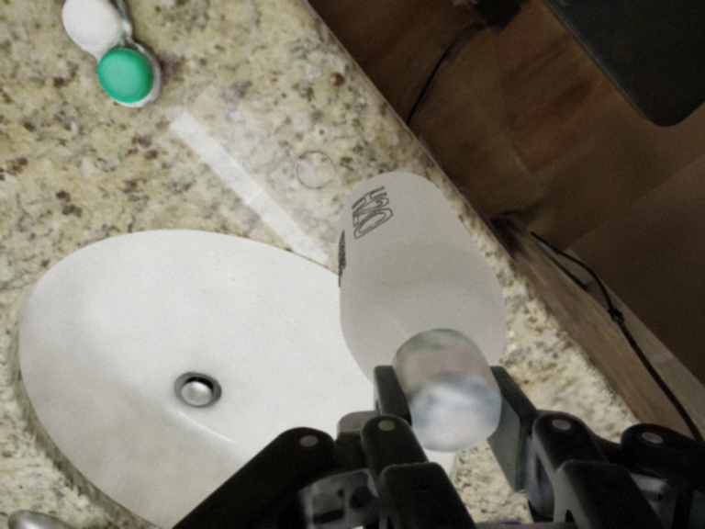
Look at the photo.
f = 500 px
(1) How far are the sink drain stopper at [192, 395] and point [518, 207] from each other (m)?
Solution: 0.992 meters
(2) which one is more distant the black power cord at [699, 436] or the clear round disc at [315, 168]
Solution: the black power cord
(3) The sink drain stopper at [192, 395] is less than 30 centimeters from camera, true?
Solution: no
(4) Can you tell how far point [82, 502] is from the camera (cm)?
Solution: 47.6 centimeters
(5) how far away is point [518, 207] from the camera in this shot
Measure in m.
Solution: 1.312 meters
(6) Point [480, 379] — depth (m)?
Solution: 0.139 meters
